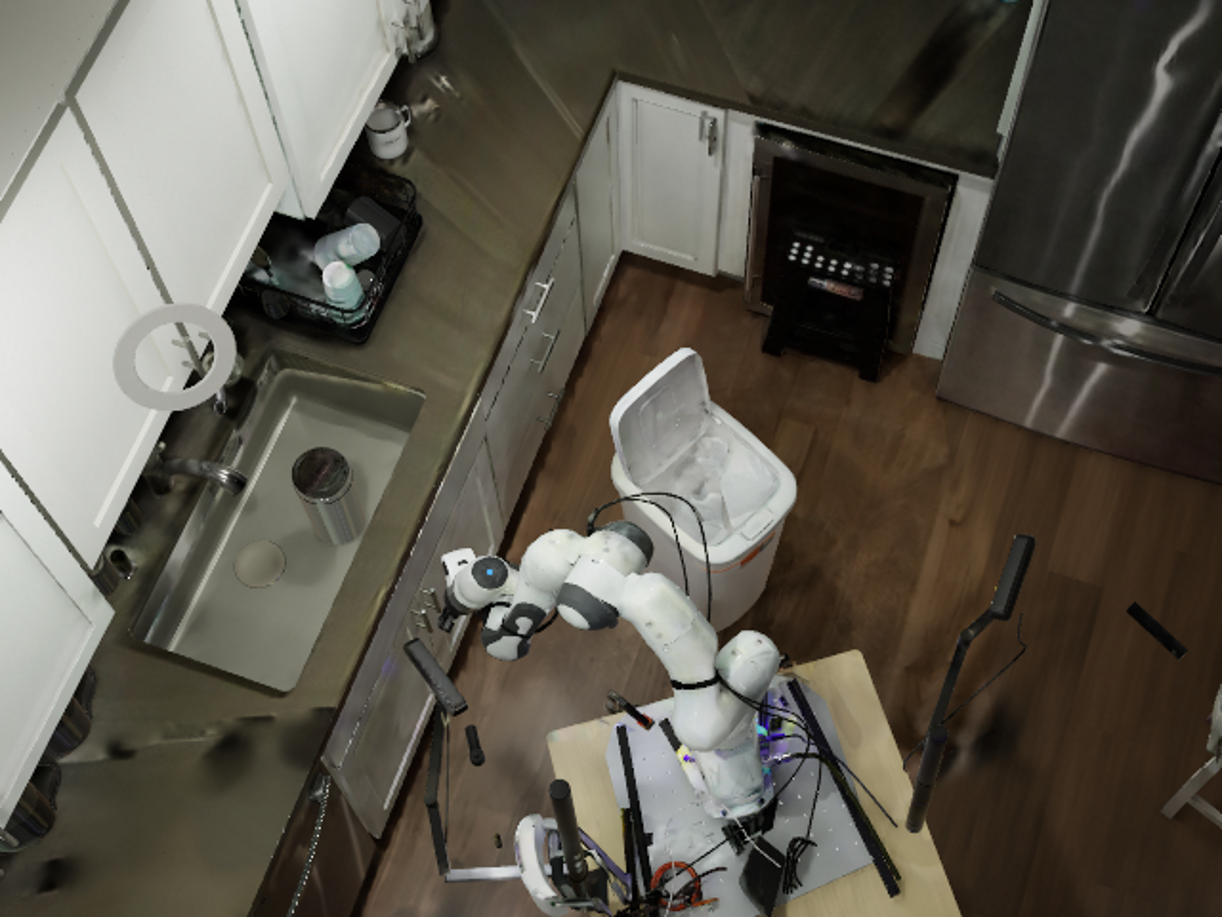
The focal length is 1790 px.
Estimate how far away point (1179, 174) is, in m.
3.667
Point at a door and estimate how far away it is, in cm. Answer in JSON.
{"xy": [296, 39], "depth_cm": 318.5}
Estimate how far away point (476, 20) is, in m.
4.276
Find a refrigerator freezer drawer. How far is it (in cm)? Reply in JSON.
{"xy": [1125, 392], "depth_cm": 444.3}
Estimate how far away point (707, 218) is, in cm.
463.8
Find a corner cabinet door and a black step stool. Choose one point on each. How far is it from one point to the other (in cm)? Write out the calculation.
Corner cabinet door: at (680, 228), depth ≈ 473.9 cm
Black step stool: at (825, 281), depth ≈ 459.6 cm
Gap across the image ≈ 39.8 cm
Depth gap = 473.9 - 459.6 = 14.3 cm
Distance = √(gap across the image² + depth gap²) = √(39.8² + 14.3²) = 42.3 cm
